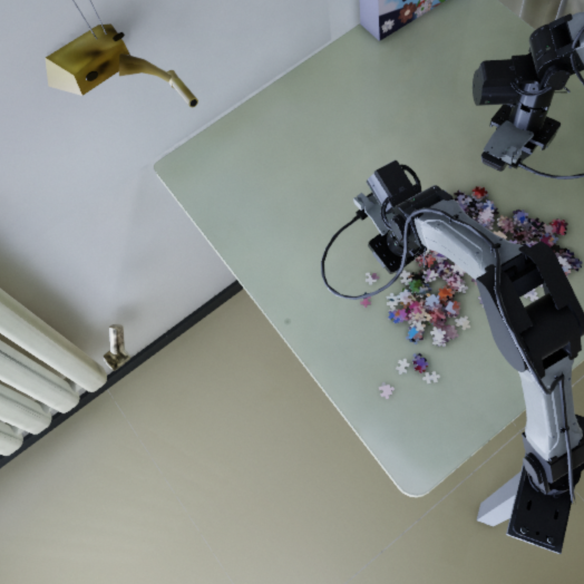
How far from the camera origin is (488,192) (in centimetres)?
129.5

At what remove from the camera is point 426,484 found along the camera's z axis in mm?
1122

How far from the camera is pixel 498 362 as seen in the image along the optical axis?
3.864 feet

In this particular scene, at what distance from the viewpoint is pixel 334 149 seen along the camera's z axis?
136.7cm

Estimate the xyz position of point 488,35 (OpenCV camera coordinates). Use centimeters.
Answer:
(40.6, -53.0, 142.7)

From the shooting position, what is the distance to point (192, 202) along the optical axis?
1.361m

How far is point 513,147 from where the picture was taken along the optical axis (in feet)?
3.653

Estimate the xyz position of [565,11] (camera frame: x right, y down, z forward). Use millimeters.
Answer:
(659, -675, 1656)

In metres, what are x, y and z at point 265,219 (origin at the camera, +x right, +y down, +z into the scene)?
(-0.049, -0.137, 1.329)

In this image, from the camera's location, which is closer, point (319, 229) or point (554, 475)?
point (554, 475)

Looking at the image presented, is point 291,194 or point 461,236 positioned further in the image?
point 291,194

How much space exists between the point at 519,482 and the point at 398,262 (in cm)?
38.7

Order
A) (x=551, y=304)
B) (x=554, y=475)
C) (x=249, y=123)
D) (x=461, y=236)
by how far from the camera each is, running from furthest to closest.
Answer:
(x=249, y=123)
(x=554, y=475)
(x=461, y=236)
(x=551, y=304)

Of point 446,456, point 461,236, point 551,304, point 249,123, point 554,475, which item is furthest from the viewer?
point 249,123

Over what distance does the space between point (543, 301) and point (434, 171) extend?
0.559 m

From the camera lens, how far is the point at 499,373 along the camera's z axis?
3.841ft

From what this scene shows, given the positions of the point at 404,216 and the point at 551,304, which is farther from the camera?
the point at 404,216

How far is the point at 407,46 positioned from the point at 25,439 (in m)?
1.394

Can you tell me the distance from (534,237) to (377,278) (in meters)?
0.289

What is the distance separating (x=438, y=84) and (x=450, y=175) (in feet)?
0.700

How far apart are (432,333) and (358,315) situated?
0.432ft

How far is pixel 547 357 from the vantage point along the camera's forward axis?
2.769ft

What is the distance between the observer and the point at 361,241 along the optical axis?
1.289 m
